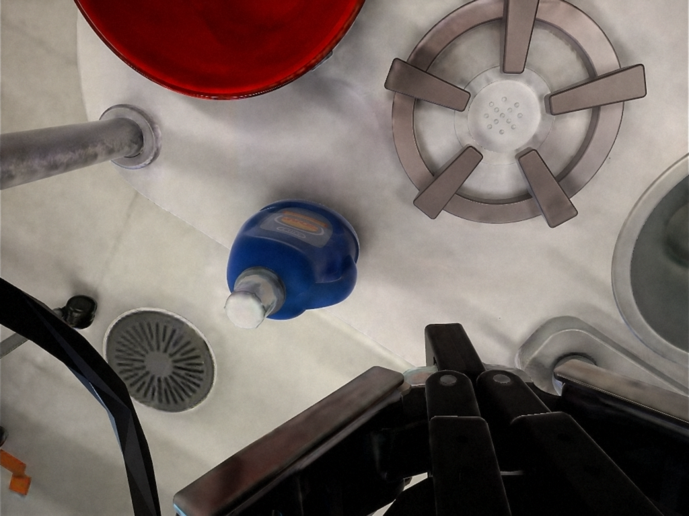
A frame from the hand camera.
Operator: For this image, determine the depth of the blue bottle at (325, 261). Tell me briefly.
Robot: About 0.270 m.
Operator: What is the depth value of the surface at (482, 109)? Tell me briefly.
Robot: Looks like 0.278 m.
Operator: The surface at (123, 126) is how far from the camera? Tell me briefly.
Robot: Maybe 0.306 m.
